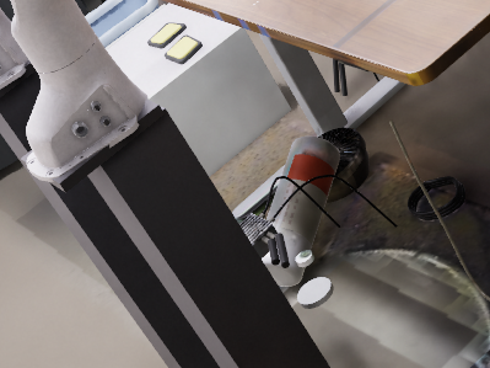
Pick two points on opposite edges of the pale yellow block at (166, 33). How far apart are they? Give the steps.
Physical span: about 9.9 cm
Opposite edges: (152, 46), (179, 23)
Apparent span = sqrt((179 - 152)^2 + (46 - 23)^2) = 35 px
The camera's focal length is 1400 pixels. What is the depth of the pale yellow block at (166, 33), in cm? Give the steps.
Distance = focal length * physical span / apparent span = 1400 * 9.9 / 35 = 396.0 cm
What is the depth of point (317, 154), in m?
3.36
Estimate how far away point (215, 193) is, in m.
2.38
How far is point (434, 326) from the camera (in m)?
2.94
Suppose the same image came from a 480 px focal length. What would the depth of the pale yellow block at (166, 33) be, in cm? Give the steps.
Distance = focal length * physical span / apparent span = 480 * 9.9 / 35 = 135.8 cm
